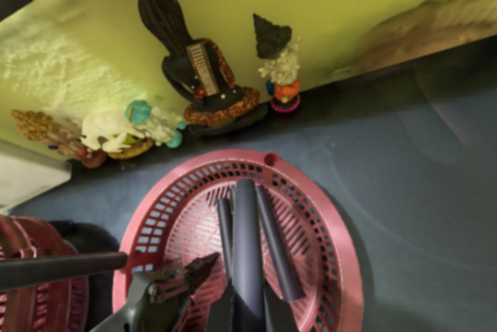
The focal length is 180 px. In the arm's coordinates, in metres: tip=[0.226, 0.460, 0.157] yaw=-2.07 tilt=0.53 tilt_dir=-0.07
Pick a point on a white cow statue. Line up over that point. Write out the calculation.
White cow statue: pixel (131, 141)
Spot straight below the gripper: (266, 259)
Offset right in the picture ≈ -0.271 m
Offset up in the picture ≈ 0.219 m
Picture right, in the arm's axes = (cos(yaw), sin(yaw)) = (cos(-2.07), sin(-2.07)) = (-0.479, -0.878)
Picture up, in the arm's axes = (-sin(yaw), cos(yaw)) = (0.878, -0.479)
Move = offset right × picture right + offset up × picture up = -0.271 × (-0.479, -0.878) + 0.219 × (0.878, -0.479) = (0.322, 0.133) m
Goal = tip + move = (0.226, 0.460) + (0.322, 0.133) = (0.548, 0.593) m
Length of the move = √(0.322² + 0.133²) = 0.348 m
Already lined up (within 0.02 m)? 0.348 ≥ 0.02, so no
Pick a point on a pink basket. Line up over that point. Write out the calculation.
Pink basket: pixel (352, 311)
Spot straight below the gripper: (266, 259)
Offset right in the picture ≈ 0.088 m
Offset up in the picture ≈ -0.038 m
Picture right, in the arm's axes = (cos(yaw), sin(yaw)) = (cos(-2.07), sin(-2.07)) = (-0.479, -0.878)
Picture up, in the arm's axes = (-sin(yaw), cos(yaw)) = (0.878, -0.479)
Move = offset right × picture right + offset up × picture up = 0.088 × (-0.479, -0.878) + (-0.038) × (0.878, -0.479) = (-0.076, -0.059) m
Goal = tip + move = (0.226, 0.460) + (-0.076, -0.059) = (0.150, 0.401) m
Length of the move = √((-0.076)² + (-0.059)²) = 0.096 m
Already lined up (within 0.02 m)? 0.096 ≥ 0.02, so no
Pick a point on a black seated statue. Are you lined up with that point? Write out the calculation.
Black seated statue: pixel (229, 100)
Spot straight below the gripper: (266, 259)
Offset right in the picture ≈ -0.043 m
Offset up in the picture ≈ 0.251 m
Picture right, in the arm's axes = (cos(yaw), sin(yaw)) = (cos(-2.07), sin(-2.07)) = (-0.479, -0.878)
Picture up, in the arm's axes = (-sin(yaw), cos(yaw)) = (0.878, -0.479)
Move = offset right × picture right + offset up × picture up = -0.043 × (-0.479, -0.878) + 0.251 × (0.878, -0.479) = (0.241, -0.082) m
Goal = tip + move = (0.226, 0.460) + (0.241, -0.082) = (0.467, 0.378) m
Length of the move = √(0.241² + (-0.082)²) = 0.255 m
Lined up (within 0.02 m)? 0.255 ≥ 0.02, so no
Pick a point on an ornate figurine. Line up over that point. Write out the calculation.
Ornate figurine: pixel (35, 127)
Spot straight below the gripper: (266, 259)
Offset right in the picture ≈ -0.362 m
Offset up in the picture ≈ 0.201 m
Picture right, in the arm's axes = (cos(yaw), sin(yaw)) = (cos(-2.07), sin(-2.07)) = (-0.479, -0.878)
Picture up, in the arm's axes = (-sin(yaw), cos(yaw)) = (0.878, -0.479)
Move = offset right × picture right + offset up × picture up = -0.362 × (-0.479, -0.878) + 0.201 × (0.878, -0.479) = (0.350, 0.222) m
Goal = tip + move = (0.226, 0.460) + (0.350, 0.222) = (0.576, 0.682) m
Length of the move = √(0.350² + 0.222²) = 0.414 m
Already lined up (within 0.02 m)? 0.414 ≥ 0.02, so no
